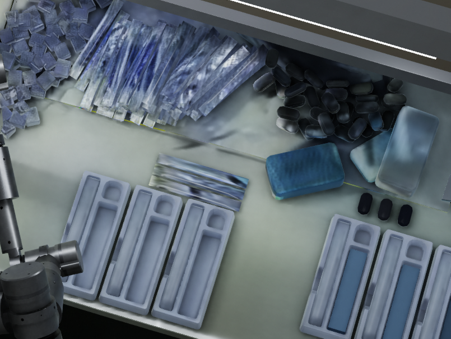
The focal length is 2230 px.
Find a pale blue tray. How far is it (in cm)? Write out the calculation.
Position in the image: (213, 221)
Endpoints: (174, 323), (211, 204)
Size in the image = √((211 - 174)² + (323 - 204)²) = 125 px
True size ≈ 24.4 cm
Depth = focal length × true size / size in the image = 2230 × 24.4 / 125 = 435.3 cm
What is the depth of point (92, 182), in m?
4.290
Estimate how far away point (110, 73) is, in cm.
435.9
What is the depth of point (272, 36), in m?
3.972
